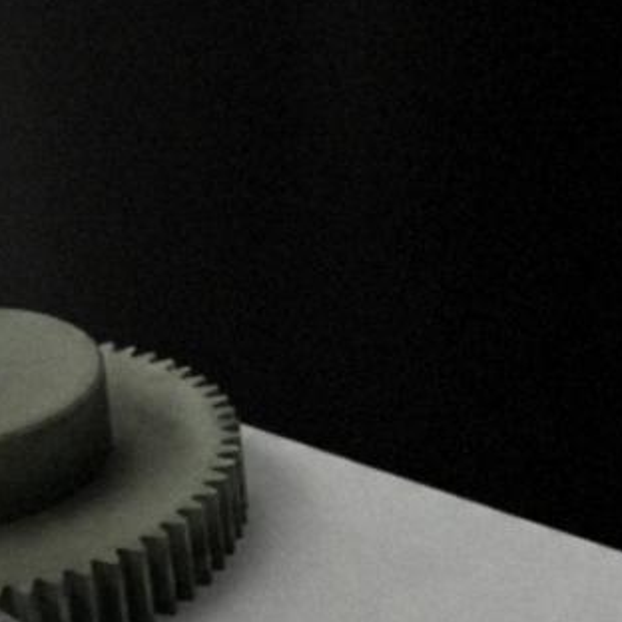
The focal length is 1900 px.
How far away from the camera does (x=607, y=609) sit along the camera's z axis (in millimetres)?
193

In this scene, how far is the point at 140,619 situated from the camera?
0.641 feet

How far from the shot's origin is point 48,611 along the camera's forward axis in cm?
18.9

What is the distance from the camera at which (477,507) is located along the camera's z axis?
21.4 cm

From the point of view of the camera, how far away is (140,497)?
20.2cm

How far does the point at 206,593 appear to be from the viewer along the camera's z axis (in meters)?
0.201

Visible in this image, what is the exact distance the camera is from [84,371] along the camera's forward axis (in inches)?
8.14

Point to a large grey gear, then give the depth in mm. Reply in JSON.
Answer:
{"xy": [50, 477], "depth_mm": 199}

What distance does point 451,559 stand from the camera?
20.4 centimetres
